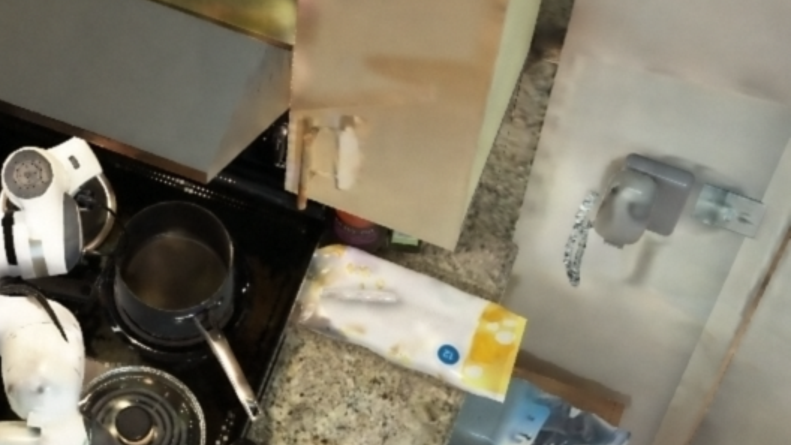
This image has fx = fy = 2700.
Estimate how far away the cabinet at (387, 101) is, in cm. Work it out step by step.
True size ≈ 24.7 cm
Opposite edges: (292, 81), (483, 123)
Apparent size = √((483 - 292)² + (123 - 81)²) = 196 px
Depth = focal length · true size / apparent size = 2700 · 24.7 / 196 = 340.3 cm
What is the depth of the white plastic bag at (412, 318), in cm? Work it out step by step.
True size ≈ 14.5 cm
Opposite edges: (394, 364), (429, 275)
Apparent size = √((429 - 394)² + (364 - 275)²) = 96 px
Depth = focal length · true size / apparent size = 2700 · 14.5 / 96 = 407.8 cm
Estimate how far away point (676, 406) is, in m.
4.568
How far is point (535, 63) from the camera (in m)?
3.647
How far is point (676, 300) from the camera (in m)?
4.202
